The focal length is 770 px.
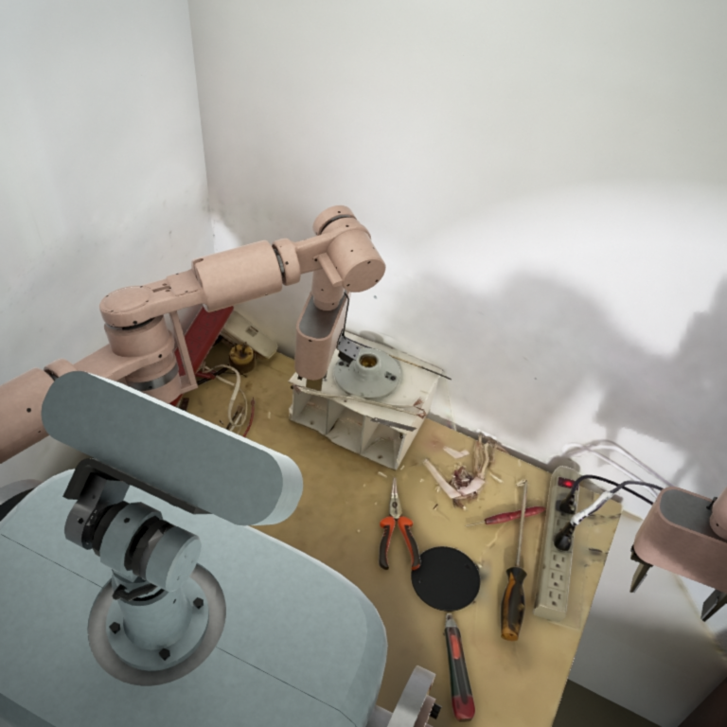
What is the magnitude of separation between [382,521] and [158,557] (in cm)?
83.8

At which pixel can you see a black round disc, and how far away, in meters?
(460, 583), 1.183 meters

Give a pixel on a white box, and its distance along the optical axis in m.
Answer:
[381,443], 1.353 m

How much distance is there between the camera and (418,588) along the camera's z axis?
3.851 feet

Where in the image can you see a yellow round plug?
(242, 364)

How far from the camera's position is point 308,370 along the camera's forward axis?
1.116 metres

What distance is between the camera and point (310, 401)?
1.407 metres

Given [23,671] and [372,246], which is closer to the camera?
[23,671]

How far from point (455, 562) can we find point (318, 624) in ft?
2.338

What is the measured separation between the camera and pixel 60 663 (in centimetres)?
50.1

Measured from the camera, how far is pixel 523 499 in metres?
1.274

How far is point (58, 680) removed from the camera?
49.4cm

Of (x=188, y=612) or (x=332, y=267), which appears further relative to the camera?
(x=332, y=267)

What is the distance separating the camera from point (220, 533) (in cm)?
57.0

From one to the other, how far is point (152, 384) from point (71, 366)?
0.103 metres

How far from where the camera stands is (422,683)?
1.780ft

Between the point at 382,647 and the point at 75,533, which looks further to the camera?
the point at 382,647

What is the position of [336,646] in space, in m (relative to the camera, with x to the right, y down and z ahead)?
(-0.018, 0.190, 0.519)

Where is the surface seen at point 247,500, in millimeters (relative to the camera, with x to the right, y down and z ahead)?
(-62, 74, 415)

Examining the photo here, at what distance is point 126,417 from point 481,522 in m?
0.905
